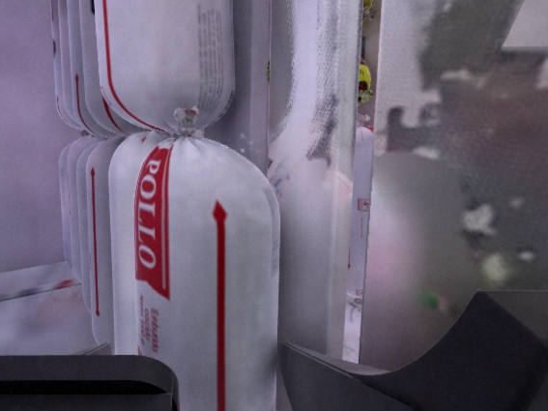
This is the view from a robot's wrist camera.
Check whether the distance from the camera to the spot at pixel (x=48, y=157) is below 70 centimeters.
yes
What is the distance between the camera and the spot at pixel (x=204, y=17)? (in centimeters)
14.0 centimeters
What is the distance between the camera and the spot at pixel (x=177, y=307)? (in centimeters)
12.2 centimeters
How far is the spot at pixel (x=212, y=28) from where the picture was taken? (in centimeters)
14.4 centimeters
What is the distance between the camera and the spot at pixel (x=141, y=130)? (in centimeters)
20.8 centimeters
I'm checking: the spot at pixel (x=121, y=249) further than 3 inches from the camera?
yes
